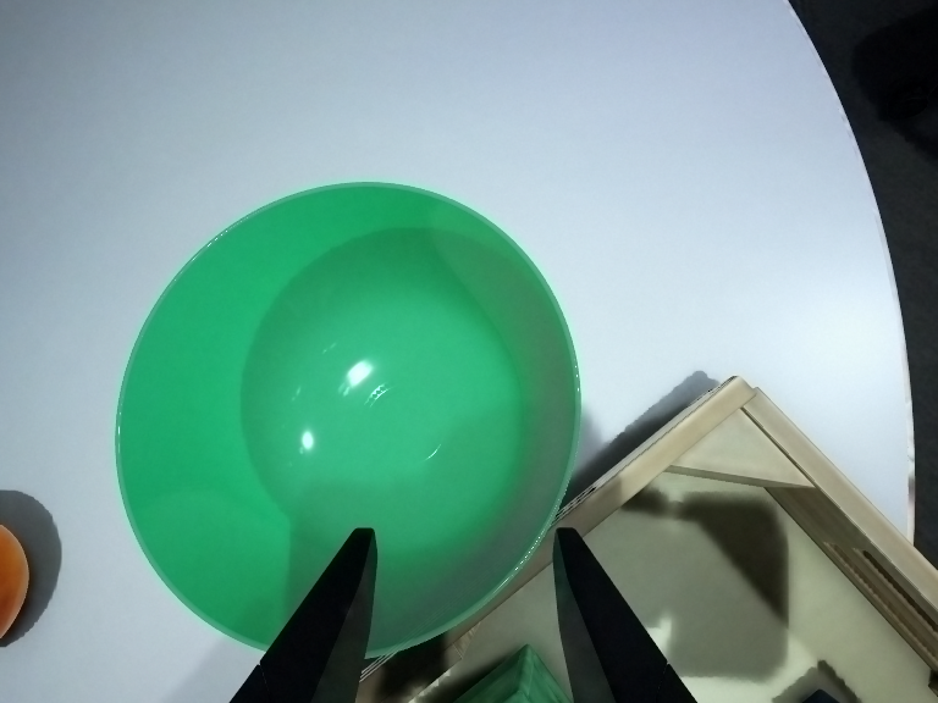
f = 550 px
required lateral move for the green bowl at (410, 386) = Left.
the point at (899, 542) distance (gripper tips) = 14 cm.
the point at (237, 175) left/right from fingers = Left 13 cm.
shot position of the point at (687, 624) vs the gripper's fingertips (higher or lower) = Lower.
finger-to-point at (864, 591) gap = 18 cm.
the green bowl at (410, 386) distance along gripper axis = 13 cm.
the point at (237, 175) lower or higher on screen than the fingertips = Higher.
